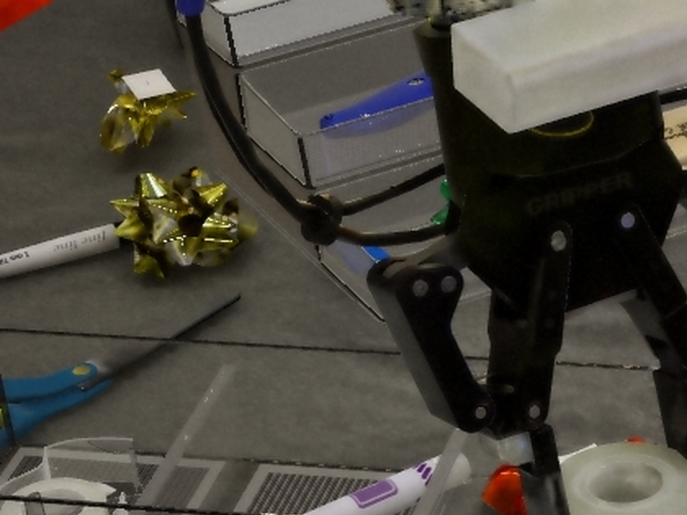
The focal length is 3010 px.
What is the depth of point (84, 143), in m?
1.570
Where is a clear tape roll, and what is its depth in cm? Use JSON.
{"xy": [642, 510], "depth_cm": 100.6}
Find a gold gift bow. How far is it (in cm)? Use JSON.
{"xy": [205, 239], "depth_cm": 142.6}
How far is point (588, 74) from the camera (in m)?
0.874
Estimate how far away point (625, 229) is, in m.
0.985
